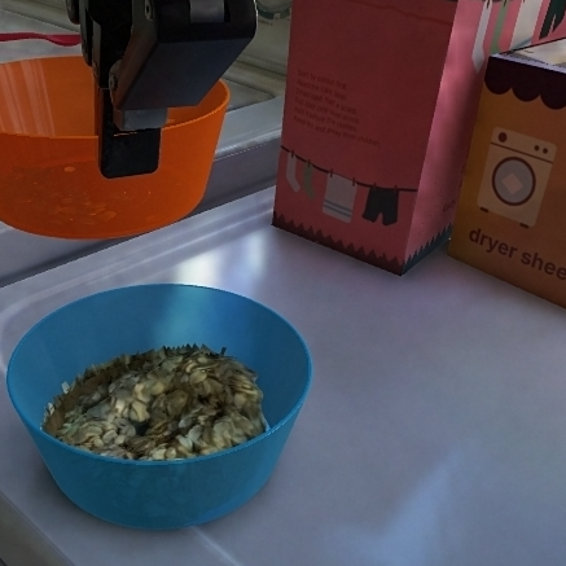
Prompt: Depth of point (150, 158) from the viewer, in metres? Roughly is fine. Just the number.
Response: 0.28

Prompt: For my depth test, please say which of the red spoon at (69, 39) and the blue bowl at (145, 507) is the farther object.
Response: red spoon

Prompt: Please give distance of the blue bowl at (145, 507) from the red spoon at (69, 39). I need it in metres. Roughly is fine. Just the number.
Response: 0.74

